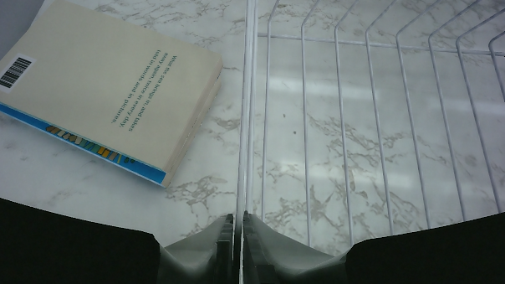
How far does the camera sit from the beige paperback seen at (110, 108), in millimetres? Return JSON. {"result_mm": 231}
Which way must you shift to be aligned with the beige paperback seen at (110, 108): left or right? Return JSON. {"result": "left"}
